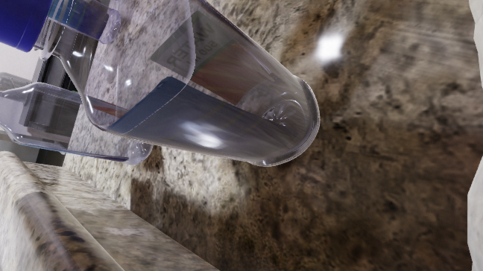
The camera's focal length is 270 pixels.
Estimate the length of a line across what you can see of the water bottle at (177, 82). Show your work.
Physical size ≈ 7.1 cm
Edge pixels: (157, 145), (205, 0)
Apparent size = √((205 - 157)² + (145 - 0)²) = 153 px
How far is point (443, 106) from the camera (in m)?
0.138
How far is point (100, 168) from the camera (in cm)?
41.8
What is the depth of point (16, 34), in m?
0.086
